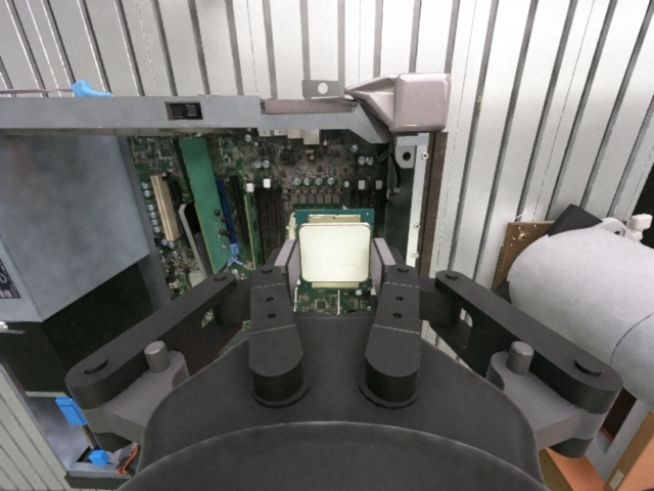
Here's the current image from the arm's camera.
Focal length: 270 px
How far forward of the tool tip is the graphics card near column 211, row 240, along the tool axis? roughly 5.4 inches
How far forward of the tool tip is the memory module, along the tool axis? roughly 7.1 inches
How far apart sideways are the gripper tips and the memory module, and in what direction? left: 4.0 inches
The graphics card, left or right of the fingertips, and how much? left: 5.5 inches
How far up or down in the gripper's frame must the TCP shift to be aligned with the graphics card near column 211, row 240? down: 1.8 inches
